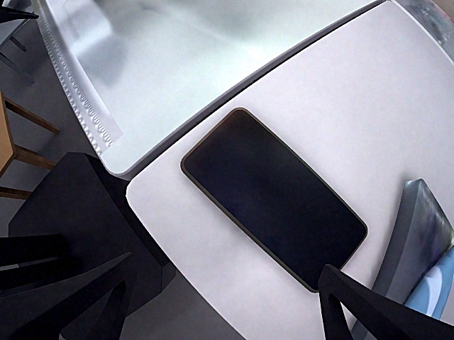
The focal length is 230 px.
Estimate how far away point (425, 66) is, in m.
0.214
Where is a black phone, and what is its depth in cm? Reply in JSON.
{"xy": [301, 214], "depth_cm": 17.4}
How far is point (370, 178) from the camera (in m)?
0.187
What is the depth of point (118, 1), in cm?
23.5
